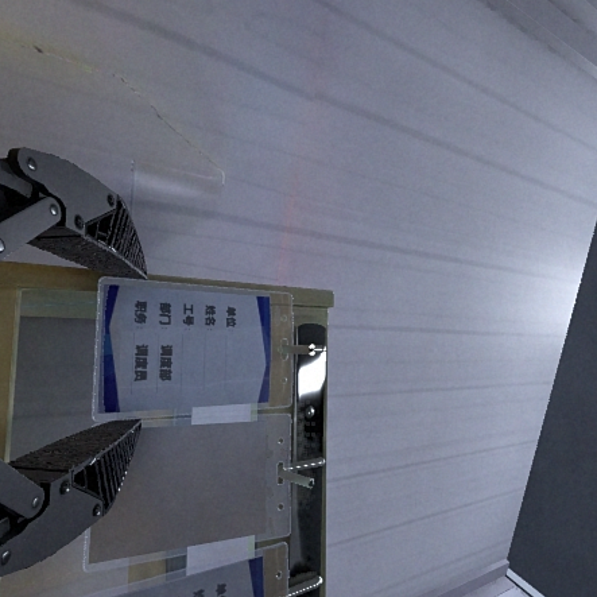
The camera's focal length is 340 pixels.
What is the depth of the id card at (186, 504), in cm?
18.9
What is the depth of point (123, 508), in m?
0.185
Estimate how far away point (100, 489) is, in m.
0.135
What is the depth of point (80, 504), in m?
0.122
